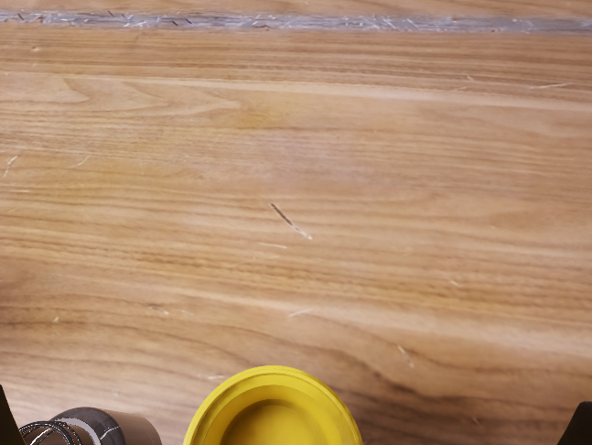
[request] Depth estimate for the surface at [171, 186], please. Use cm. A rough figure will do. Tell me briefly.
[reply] Maybe 30 cm.
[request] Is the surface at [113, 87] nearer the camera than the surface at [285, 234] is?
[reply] no
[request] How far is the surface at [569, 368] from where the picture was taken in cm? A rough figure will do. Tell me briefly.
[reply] Approximately 23 cm.
